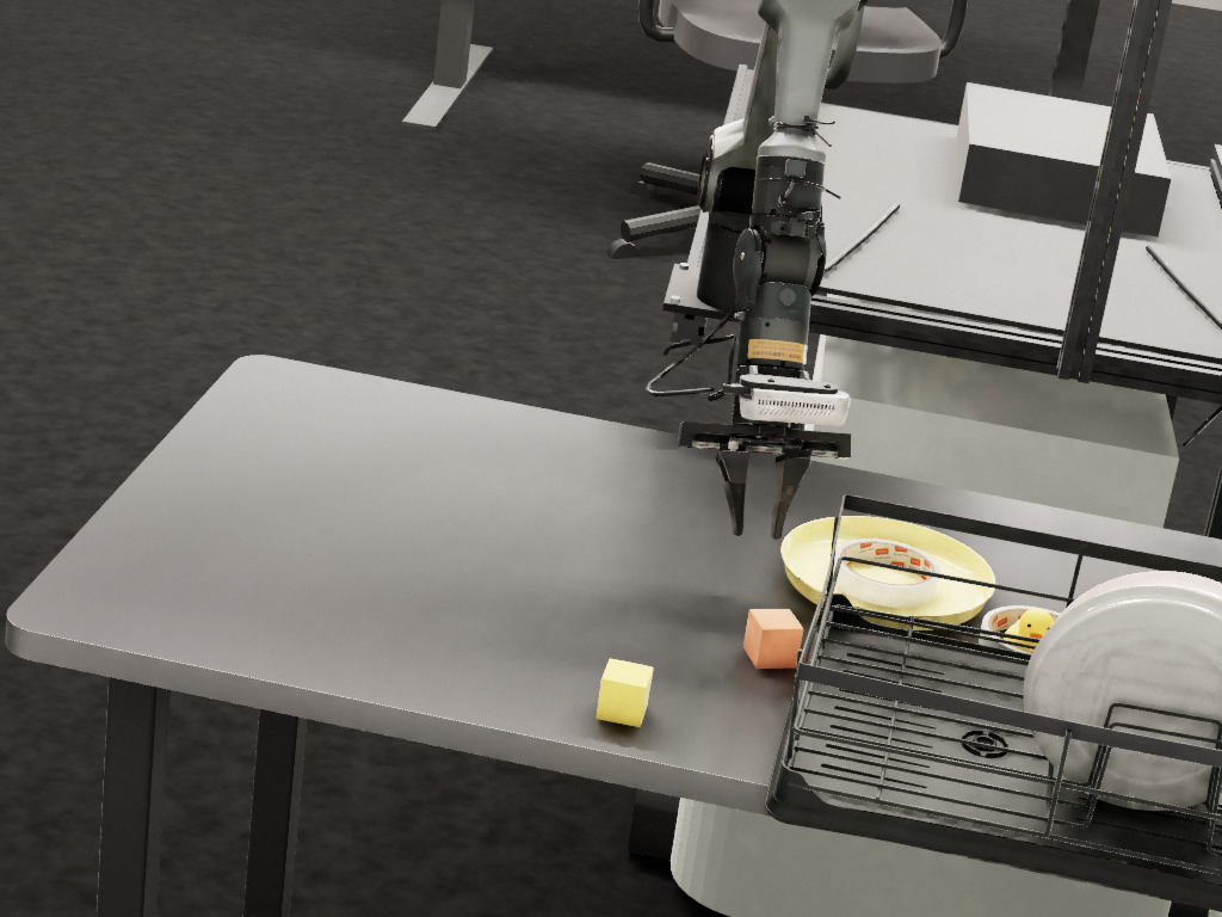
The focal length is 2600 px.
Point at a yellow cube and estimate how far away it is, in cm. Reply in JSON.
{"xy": [631, 703], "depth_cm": 194.7}
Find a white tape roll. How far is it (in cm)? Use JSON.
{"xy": [855, 584], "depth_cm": 218.2}
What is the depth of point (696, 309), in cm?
244.6
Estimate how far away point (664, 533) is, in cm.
226.4
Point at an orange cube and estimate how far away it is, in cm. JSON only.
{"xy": [773, 633], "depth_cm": 205.0}
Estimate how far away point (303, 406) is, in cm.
241.3
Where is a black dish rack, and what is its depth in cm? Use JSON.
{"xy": [971, 524], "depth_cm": 205.9}
